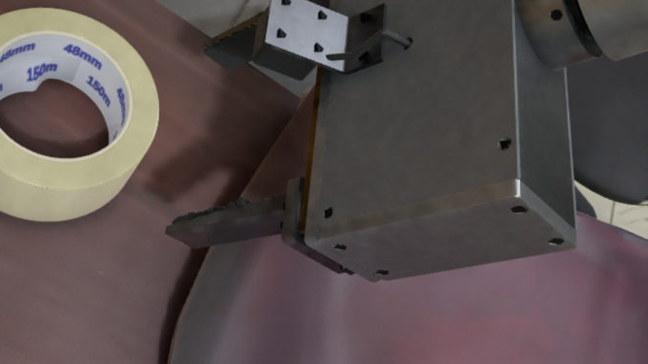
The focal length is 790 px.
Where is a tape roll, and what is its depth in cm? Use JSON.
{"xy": [31, 182], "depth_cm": 39.5}
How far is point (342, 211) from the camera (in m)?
0.278
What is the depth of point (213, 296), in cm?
41.2
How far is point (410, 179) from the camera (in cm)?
26.4
